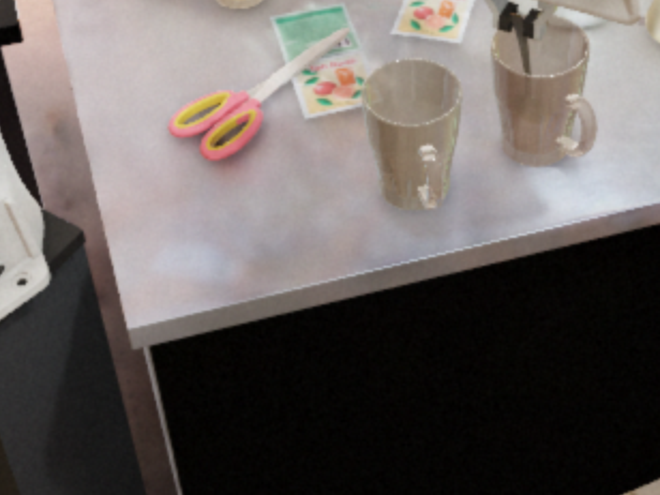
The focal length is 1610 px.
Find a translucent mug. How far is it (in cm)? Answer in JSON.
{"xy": [414, 93], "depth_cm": 133.9}
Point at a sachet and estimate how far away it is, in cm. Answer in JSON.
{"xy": [316, 24], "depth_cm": 151.2}
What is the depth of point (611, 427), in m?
1.601
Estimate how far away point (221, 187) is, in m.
1.377
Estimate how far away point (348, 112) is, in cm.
143.5
